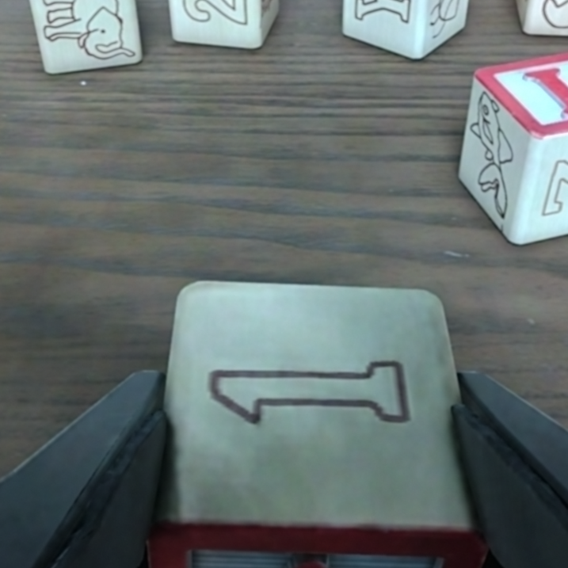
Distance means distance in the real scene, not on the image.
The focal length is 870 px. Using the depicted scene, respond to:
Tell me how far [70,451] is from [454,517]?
3.3 centimetres

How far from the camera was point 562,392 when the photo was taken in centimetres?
17.1

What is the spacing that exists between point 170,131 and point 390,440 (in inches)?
6.84

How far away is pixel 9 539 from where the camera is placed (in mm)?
51

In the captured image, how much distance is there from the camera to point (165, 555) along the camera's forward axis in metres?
0.077

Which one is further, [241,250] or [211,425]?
[241,250]

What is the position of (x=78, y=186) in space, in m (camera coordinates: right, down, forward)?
(-0.053, -0.025, 0.221)

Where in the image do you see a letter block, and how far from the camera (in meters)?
(93, 33), 0.256 meters

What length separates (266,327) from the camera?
90mm

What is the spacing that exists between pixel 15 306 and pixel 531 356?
11.0 cm

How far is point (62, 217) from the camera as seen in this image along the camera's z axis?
0.212m

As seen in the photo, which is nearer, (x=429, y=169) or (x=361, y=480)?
(x=361, y=480)

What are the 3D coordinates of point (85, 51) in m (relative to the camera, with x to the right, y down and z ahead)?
(-0.060, -0.070, 0.259)

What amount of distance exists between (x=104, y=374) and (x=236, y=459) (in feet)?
0.336

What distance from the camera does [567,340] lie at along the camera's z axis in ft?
0.595

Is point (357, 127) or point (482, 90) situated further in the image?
point (357, 127)

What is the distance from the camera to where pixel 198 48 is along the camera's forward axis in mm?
274

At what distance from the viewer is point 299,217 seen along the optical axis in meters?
0.211
